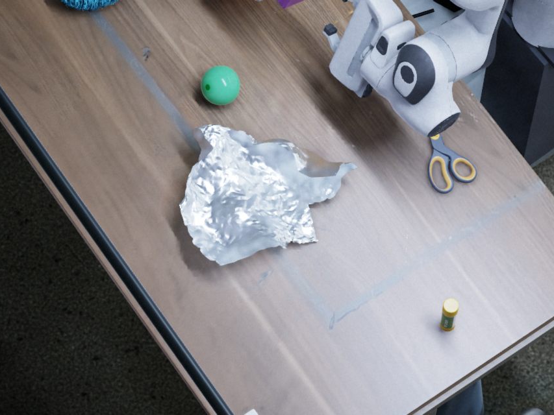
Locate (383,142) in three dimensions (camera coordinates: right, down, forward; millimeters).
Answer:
(190, -117, 4554)

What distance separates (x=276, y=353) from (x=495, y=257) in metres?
0.42

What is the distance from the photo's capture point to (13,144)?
5.48 m

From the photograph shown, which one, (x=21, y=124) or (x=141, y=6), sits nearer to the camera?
(x=21, y=124)

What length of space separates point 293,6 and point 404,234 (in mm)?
486

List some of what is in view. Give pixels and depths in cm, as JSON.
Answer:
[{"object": "silver aluminum foil", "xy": [251, 193], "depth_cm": 449.3}, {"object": "green balloon", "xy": [226, 82], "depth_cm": 452.4}]

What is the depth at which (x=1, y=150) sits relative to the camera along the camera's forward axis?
17.977 feet

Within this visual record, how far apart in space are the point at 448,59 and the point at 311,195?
417 mm

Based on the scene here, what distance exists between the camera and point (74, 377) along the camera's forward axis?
17.360ft

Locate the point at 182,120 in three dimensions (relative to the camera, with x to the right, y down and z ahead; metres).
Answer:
(-0.170, -0.157, 4.571)

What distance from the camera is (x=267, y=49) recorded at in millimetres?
4622

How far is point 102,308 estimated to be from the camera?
17.541 ft

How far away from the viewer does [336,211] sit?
14.784ft

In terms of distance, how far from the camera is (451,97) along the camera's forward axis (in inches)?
168.17

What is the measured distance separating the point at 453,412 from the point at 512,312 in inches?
25.92

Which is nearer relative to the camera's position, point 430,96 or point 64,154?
point 430,96

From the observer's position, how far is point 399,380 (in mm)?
4391
